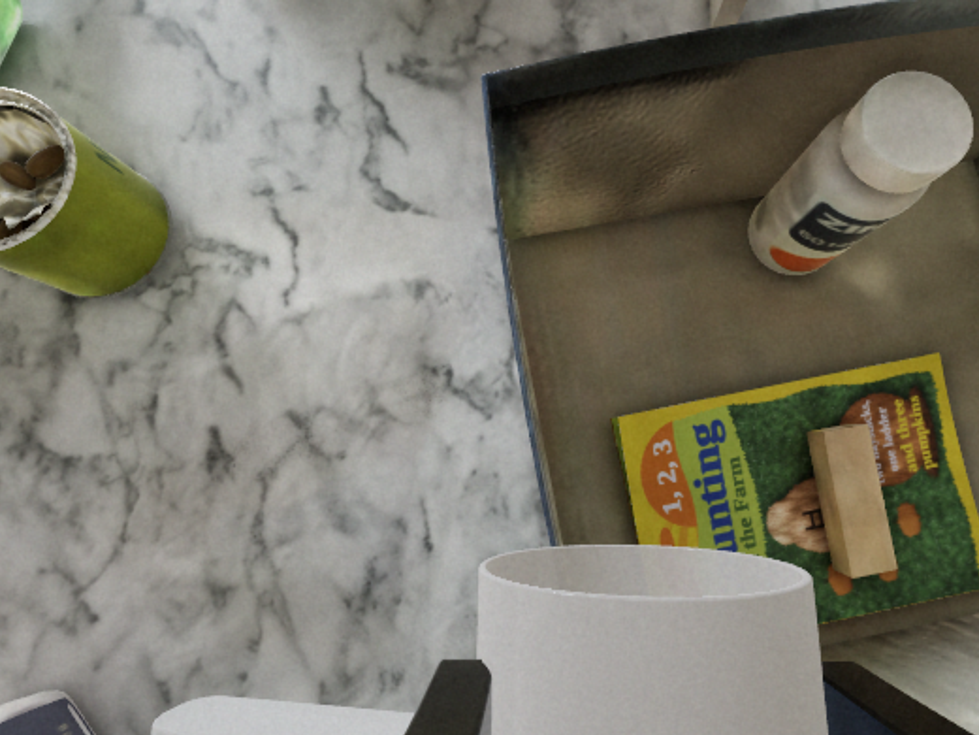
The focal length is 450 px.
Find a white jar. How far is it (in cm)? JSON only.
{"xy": [786, 234], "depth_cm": 24.4}
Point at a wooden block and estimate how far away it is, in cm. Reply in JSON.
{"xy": [857, 547], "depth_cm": 23.2}
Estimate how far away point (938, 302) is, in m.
0.275
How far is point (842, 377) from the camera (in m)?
0.252
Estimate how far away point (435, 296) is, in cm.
27.5
